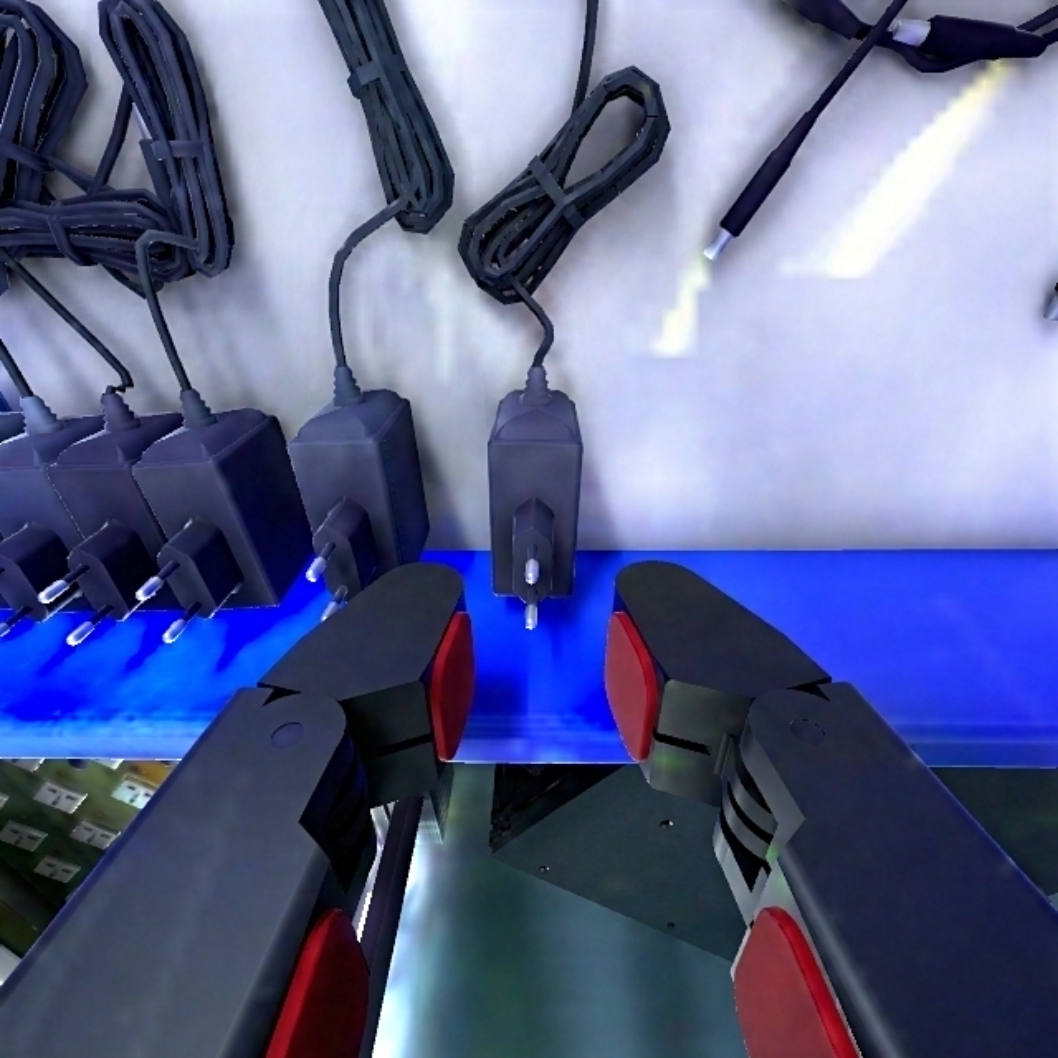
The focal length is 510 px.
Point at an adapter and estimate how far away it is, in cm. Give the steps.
Pixel: (531, 425)
Endpoints: (535, 366), (535, 624)
Span in pixels = 624 − 366 = 258 px
Real span ≈ 9.1 cm
Distance = focal length × real span / span in pixels = 510 × 9.1 / 258 = 18.0 cm
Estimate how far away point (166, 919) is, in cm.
7.1
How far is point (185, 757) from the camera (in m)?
0.094
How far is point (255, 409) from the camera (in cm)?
21.8
